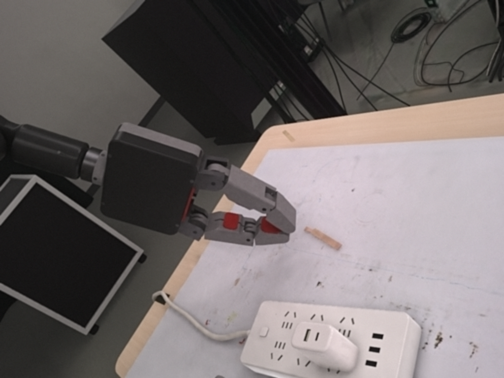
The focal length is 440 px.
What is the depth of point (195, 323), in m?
0.687
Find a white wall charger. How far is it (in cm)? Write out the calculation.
Location: (322, 336)
Edges: (296, 325), (354, 366)
Span in the image = sqrt((354 - 296)^2 + (366 - 325)^2) = 71 px
Physical span: about 6.9 cm
Depth = focal length * physical span / span in the image = 440 * 6.9 / 71 = 42.8 cm
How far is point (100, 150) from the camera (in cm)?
57.3
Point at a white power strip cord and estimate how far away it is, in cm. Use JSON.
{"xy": [192, 321], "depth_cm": 69.4}
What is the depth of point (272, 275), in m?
0.651
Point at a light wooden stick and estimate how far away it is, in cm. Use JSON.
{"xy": [330, 240], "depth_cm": 61.1}
